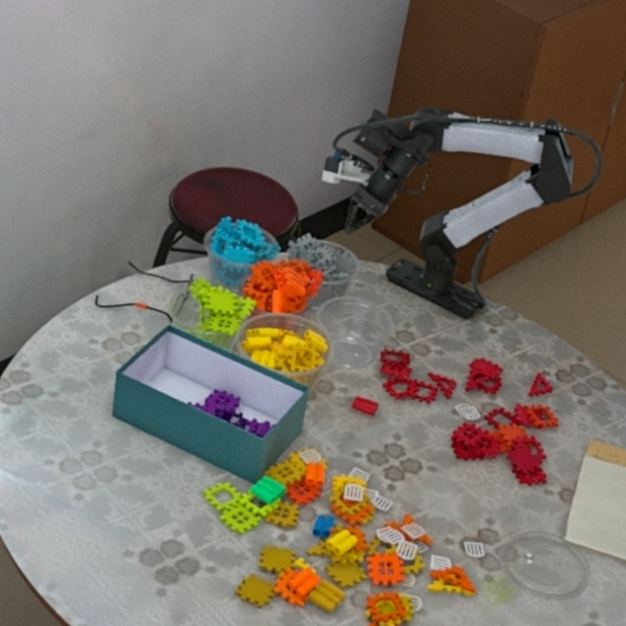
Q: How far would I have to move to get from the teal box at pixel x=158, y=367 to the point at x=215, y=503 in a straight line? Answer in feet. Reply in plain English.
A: I'd say 1.1 feet.
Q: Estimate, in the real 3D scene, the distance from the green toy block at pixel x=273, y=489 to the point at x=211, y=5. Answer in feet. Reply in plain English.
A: I get 4.9 feet.
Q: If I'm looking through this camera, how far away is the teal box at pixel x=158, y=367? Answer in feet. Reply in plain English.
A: Estimated at 8.9 feet.
